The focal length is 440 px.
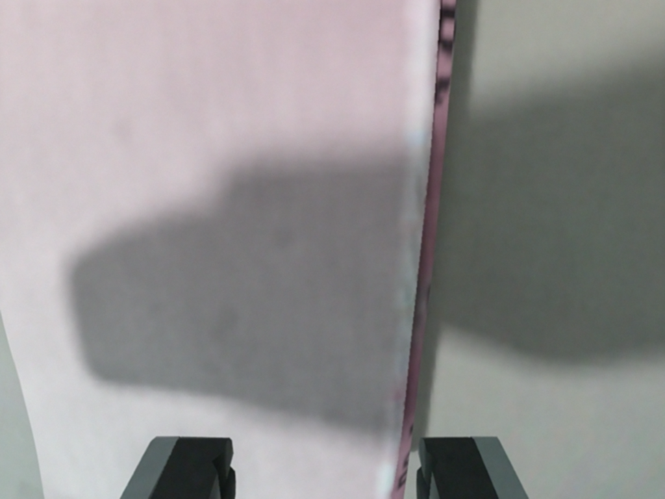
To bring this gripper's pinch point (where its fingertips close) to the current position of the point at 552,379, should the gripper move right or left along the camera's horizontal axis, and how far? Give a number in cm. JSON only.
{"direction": "right", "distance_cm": 8.1}

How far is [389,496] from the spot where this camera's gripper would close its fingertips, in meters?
0.04

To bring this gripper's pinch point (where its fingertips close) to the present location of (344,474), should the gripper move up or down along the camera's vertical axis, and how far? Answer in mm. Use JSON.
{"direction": "down", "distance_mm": 18}

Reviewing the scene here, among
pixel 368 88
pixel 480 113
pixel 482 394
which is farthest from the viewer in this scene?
pixel 482 394

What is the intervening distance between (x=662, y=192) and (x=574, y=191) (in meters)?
0.03

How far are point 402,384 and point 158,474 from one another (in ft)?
0.20

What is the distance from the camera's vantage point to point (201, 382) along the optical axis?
0.12 meters

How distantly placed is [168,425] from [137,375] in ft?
0.06

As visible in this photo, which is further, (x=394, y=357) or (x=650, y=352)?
(x=650, y=352)

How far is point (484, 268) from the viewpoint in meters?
0.15

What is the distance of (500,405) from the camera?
16.6 centimetres

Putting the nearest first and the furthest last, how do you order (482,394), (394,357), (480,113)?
(394,357)
(480,113)
(482,394)

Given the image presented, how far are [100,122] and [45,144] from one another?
1.6cm

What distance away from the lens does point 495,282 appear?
0.15 m

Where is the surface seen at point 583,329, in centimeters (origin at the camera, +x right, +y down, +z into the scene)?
(8.6, 2.7, 15.1)

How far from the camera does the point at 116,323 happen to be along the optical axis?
118 mm

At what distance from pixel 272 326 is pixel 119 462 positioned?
68mm

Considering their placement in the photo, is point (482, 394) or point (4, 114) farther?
point (482, 394)

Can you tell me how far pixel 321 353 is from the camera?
0.370ft

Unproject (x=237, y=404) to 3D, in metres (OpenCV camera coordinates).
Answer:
(-0.026, 0.042, 0.120)

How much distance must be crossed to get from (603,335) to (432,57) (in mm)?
119

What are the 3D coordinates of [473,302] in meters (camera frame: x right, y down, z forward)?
(0.049, 0.018, 0.155)

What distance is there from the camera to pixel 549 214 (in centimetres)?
14.1

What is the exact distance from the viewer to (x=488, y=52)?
0.424ft

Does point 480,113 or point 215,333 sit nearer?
point 215,333

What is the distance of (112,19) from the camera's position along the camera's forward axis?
92mm

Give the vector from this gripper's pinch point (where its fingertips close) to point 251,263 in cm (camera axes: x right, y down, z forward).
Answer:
(-1.8, -3.9, 1.6)
